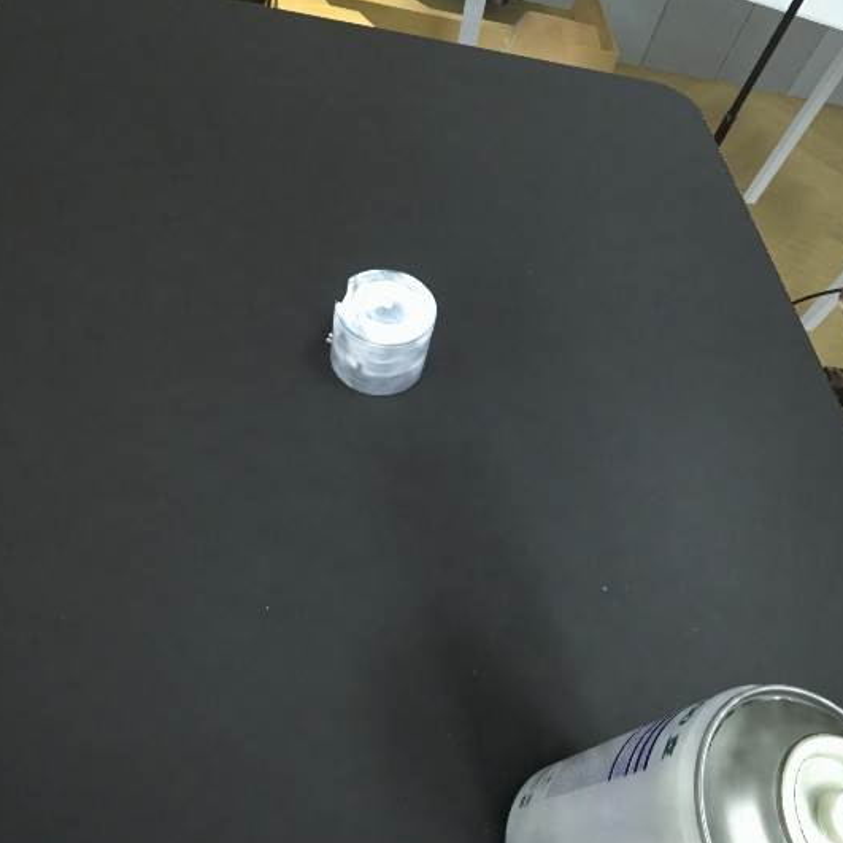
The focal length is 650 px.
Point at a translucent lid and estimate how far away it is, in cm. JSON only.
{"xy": [378, 304], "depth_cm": 37.4}
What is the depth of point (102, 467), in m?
0.332
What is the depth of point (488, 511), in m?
0.364
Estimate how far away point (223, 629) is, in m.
0.298
